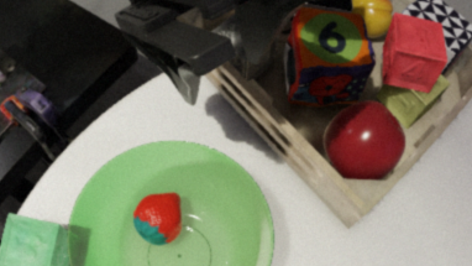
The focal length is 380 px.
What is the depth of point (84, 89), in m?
0.497
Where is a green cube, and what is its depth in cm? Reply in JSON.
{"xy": [35, 246], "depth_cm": 27.0}
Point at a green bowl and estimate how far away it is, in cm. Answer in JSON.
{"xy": [235, 227], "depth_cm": 32.5}
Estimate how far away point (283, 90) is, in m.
0.426
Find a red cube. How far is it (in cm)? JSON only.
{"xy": [404, 63], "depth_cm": 35.0}
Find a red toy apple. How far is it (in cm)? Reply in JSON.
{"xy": [373, 133], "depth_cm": 31.5}
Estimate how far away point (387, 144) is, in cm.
31.5
